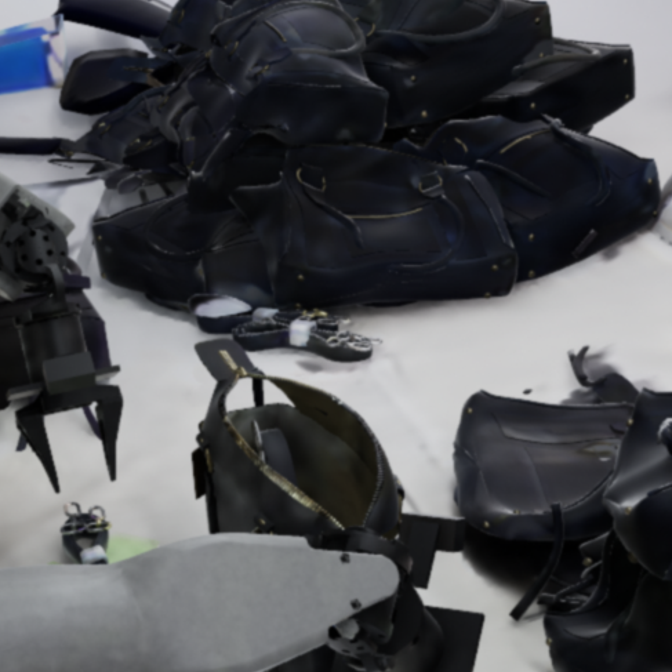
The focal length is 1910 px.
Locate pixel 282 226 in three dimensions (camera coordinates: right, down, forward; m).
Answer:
(-0.064, -0.130, 2.279)

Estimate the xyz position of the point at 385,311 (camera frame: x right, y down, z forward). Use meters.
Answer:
(0.060, -0.030, 2.333)

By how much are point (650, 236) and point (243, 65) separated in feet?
1.873

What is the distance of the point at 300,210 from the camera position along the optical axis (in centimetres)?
231.3

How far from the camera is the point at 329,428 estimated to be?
5.394ft

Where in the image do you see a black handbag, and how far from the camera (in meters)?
[320, 257], 2.267 meters

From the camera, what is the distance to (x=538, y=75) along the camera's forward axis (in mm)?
2588

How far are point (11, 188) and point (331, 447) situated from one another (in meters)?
0.401

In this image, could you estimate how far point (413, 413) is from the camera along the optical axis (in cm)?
206.6

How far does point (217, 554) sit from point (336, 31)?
1.387 metres

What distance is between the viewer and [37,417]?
5.612 ft

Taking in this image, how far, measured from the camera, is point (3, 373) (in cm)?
213.4

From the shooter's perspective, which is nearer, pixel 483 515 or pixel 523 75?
pixel 483 515

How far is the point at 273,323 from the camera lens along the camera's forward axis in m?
2.263

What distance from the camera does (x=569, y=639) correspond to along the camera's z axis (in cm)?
152.0

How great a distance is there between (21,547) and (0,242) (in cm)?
30.9
